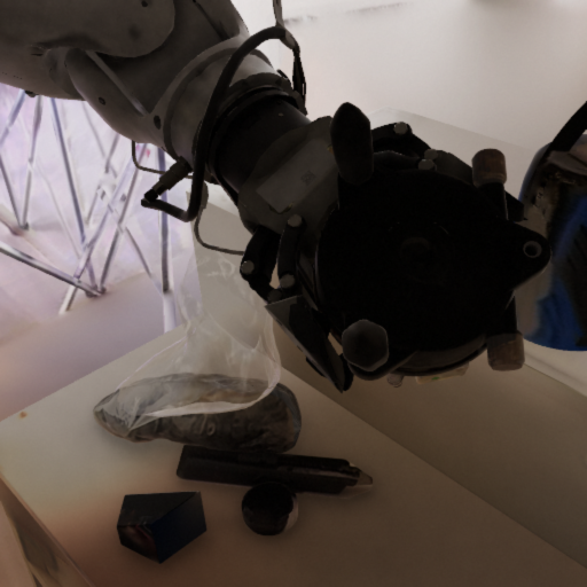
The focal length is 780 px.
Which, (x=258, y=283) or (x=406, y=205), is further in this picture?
(x=258, y=283)

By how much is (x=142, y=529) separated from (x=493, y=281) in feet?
1.12

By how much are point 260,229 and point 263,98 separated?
7.3cm

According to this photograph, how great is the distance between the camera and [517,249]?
13.73 inches

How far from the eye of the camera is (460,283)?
34.3 cm

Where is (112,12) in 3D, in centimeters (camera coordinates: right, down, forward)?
(-10.2, -15.9, 43.7)

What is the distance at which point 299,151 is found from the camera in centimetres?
41.1

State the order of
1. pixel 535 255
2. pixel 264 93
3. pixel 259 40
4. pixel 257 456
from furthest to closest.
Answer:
pixel 257 456, pixel 264 93, pixel 259 40, pixel 535 255

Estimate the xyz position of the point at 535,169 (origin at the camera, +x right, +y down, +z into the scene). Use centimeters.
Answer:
(15.5, -8.0, 49.7)

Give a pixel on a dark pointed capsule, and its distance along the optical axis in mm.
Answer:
(359,155), 340 mm

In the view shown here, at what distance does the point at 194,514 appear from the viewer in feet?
1.90

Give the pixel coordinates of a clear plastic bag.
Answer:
(178, 394)

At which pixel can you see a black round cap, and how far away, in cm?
[268, 501], 61.2 cm

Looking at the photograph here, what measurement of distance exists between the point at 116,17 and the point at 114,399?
0.35 metres

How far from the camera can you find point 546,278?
19.98 inches

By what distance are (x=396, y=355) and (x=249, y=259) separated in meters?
0.10

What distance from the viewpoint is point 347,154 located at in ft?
1.11

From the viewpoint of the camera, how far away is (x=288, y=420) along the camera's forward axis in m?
0.65

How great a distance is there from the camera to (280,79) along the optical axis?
44.2 cm

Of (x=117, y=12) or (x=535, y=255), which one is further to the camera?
(x=117, y=12)

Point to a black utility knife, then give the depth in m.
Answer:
[279, 468], 0.636 m
